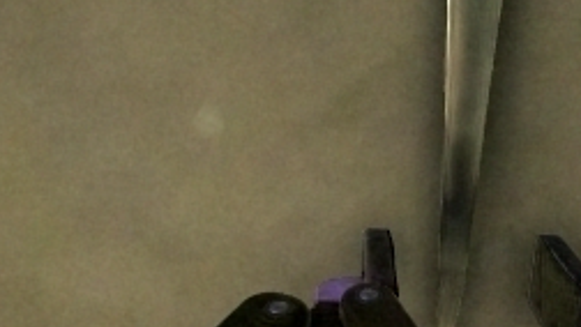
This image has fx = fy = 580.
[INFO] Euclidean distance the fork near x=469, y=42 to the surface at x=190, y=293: 4.5 inches
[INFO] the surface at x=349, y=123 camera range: 6.7 inches
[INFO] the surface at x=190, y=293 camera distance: 7.5 inches
